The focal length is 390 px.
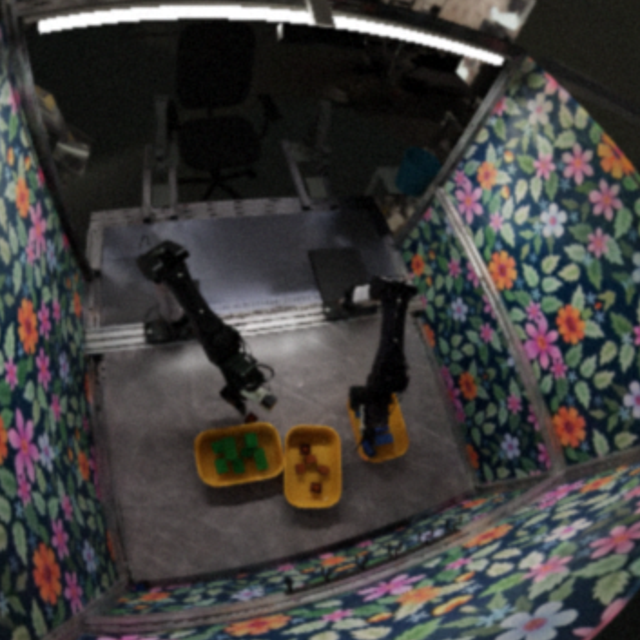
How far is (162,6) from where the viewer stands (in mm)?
481

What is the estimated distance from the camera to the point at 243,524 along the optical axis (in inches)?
39.15

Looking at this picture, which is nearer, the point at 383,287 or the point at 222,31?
the point at 383,287

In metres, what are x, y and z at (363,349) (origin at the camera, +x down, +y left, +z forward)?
(0.102, -0.152, 1.347)

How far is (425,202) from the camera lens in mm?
1322

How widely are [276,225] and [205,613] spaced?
1.324 meters

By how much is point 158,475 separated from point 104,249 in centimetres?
82.7

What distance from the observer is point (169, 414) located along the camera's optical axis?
3.549 ft

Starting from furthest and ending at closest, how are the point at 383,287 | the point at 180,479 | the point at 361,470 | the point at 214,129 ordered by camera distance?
1. the point at 214,129
2. the point at 361,470
3. the point at 180,479
4. the point at 383,287

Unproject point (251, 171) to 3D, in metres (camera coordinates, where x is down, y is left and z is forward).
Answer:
(-1.026, 0.481, 2.512)

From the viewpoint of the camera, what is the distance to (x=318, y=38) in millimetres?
553

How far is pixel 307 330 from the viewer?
1.324 meters

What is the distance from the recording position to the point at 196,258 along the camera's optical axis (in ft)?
4.411

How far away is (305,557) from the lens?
101.4 centimetres

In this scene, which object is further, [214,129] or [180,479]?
[214,129]

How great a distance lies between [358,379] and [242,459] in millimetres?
469

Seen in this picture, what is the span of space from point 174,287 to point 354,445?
0.736m

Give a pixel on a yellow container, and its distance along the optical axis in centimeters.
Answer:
(203, 445), 106.8 centimeters
